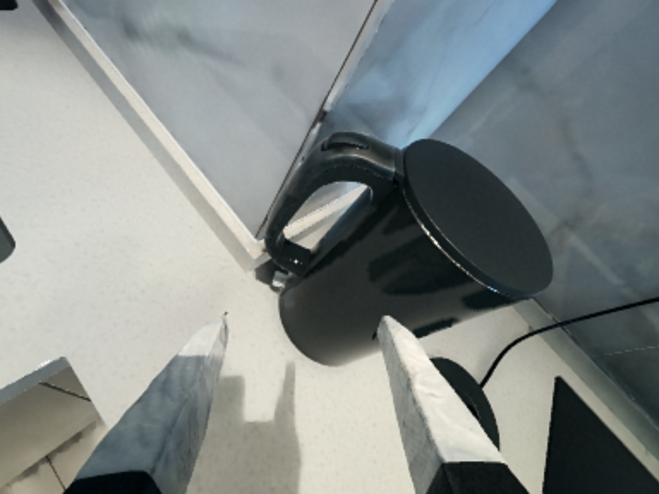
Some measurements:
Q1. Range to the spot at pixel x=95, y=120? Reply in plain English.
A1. Looks like 0.329 meters.

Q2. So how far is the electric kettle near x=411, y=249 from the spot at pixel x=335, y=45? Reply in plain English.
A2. ~0.131 meters

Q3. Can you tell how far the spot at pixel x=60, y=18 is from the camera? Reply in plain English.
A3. It's 0.337 meters away.

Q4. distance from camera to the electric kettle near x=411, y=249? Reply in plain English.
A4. 0.169 meters or so.

